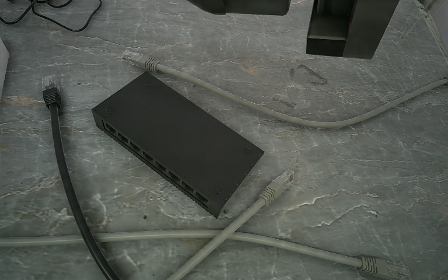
Depth reading at the grey network cable near x=139, y=62, in centimetres? Answer in JSON.
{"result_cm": 31}
Hey, how wide's the black flat box near x=211, y=163, in centimetres? Answer in JSON.
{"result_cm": 7}
Along its longest axis, how long is the black flat box near x=211, y=163, in centimetres? Answer in JSON.
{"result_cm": 14}
Depth of the black network cable near x=50, y=91 from the viewer, in centimetres? Answer in JSON.
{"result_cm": 26}
